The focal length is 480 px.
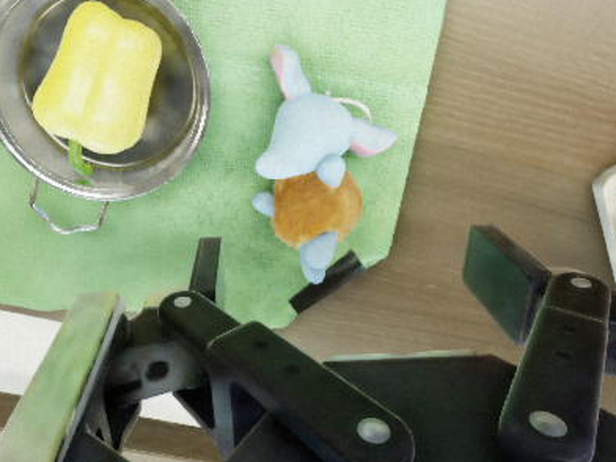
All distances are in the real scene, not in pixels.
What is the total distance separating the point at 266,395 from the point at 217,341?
0.053ft

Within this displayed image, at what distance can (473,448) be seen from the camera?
79 millimetres

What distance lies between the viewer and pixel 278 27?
8.98 inches

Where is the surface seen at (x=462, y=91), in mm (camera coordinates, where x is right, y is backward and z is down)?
(79, -259, -72)

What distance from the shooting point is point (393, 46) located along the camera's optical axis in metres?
0.241

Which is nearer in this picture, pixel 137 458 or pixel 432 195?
pixel 137 458

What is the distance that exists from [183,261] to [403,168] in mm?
132

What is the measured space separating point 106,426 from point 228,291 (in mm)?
191

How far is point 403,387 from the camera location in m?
0.092

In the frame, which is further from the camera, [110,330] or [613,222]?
[613,222]

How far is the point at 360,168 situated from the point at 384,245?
48 mm

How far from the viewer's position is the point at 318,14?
0.229m

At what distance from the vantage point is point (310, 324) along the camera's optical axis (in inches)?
11.95

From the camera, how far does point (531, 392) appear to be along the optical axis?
0.082 meters

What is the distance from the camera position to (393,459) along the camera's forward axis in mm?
69

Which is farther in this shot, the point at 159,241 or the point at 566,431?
the point at 159,241

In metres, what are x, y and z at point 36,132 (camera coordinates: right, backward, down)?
(-0.133, -0.221, -0.048)

